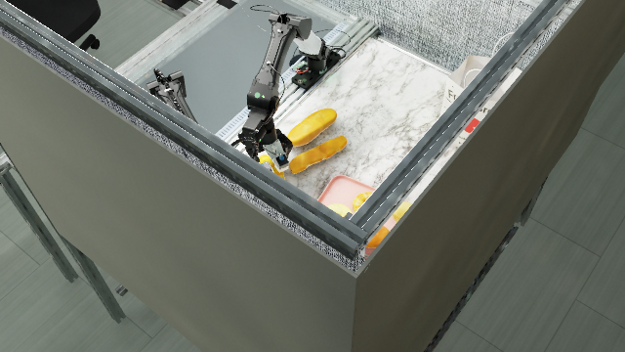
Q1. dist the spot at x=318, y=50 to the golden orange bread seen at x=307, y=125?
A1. approximately 0.8 ft

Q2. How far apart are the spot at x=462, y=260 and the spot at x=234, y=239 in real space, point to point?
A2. approximately 2.2 ft

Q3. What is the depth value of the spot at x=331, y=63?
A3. approximately 7.3 ft

